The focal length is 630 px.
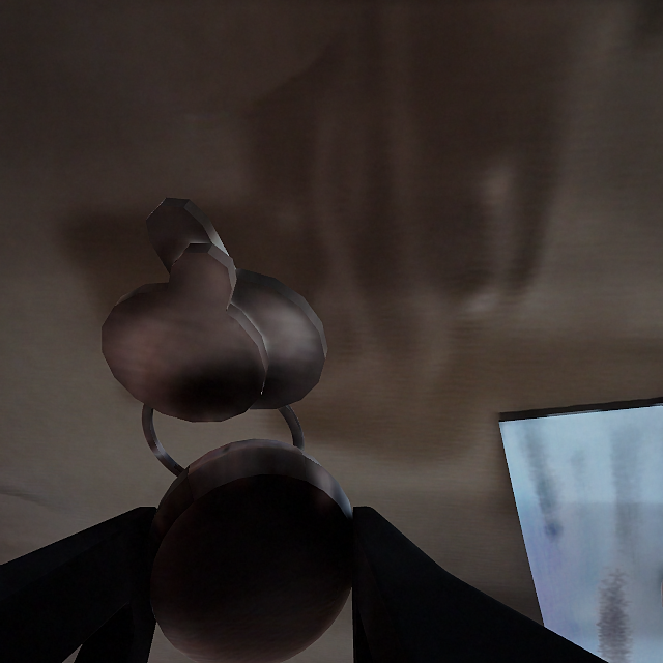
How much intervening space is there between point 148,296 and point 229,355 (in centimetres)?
1.2

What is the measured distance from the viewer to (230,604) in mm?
89

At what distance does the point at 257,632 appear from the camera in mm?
96

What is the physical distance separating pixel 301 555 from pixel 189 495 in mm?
20

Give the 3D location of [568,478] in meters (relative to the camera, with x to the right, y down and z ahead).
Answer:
(0.065, 0.040, 0.173)

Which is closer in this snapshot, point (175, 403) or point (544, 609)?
point (175, 403)

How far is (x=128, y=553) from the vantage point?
0.080 m

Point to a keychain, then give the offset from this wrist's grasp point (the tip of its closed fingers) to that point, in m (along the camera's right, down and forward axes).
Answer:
(246, 599), offset (-0.001, 0.006, -0.007)

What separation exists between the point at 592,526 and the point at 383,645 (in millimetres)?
151

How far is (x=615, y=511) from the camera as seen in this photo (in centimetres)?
17.8

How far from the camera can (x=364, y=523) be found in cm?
8.1

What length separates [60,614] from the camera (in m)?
0.062

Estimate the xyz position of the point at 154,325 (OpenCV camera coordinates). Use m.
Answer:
(-0.021, -0.001, 0.075)

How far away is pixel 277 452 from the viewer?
0.079 meters

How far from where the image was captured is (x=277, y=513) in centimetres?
8.0

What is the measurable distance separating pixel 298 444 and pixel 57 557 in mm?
33

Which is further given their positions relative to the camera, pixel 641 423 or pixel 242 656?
pixel 641 423

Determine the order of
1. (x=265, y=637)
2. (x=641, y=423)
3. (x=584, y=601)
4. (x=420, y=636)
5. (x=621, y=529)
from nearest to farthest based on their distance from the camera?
(x=420, y=636) < (x=265, y=637) < (x=641, y=423) < (x=621, y=529) < (x=584, y=601)
